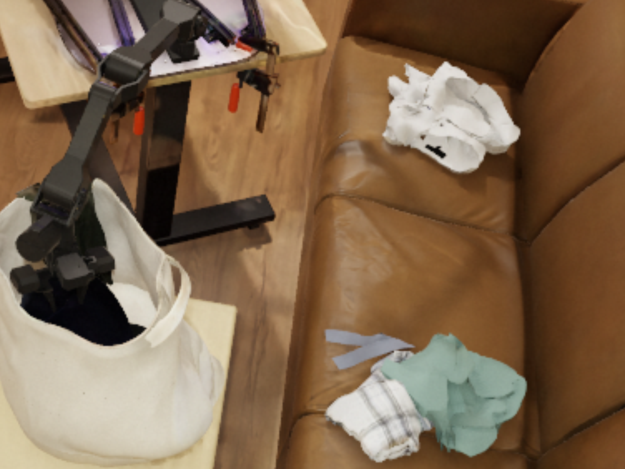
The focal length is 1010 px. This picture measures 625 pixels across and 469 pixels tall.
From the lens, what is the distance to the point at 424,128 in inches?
99.58

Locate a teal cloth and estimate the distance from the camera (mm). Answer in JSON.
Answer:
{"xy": [459, 383], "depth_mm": 2060}

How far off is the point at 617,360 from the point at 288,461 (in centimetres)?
70.2

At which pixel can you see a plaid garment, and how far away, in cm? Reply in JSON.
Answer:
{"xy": [388, 438], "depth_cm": 199.0}

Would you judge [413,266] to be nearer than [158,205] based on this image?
Yes

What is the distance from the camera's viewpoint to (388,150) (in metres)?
2.558

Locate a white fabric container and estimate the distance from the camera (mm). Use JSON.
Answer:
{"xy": [110, 406], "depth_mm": 1709}

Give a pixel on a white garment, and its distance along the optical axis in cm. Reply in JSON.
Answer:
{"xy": [434, 100], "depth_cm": 253.6}

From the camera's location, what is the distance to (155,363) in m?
1.691

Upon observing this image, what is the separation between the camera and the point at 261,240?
288.9 centimetres

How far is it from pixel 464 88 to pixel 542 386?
32.06 inches

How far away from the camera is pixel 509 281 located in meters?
2.420

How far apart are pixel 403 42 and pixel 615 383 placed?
4.015 feet

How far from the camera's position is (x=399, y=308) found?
2.282 meters

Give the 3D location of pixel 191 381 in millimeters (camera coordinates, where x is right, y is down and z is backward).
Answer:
(-222, 271, -1856)

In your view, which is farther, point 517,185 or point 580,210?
point 517,185

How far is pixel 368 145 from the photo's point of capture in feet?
8.366

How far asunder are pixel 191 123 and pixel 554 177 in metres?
1.158

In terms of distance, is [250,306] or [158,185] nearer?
[158,185]

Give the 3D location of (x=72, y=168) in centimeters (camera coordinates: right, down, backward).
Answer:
(-42.3, -11.6, -177.3)

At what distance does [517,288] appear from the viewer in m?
2.409
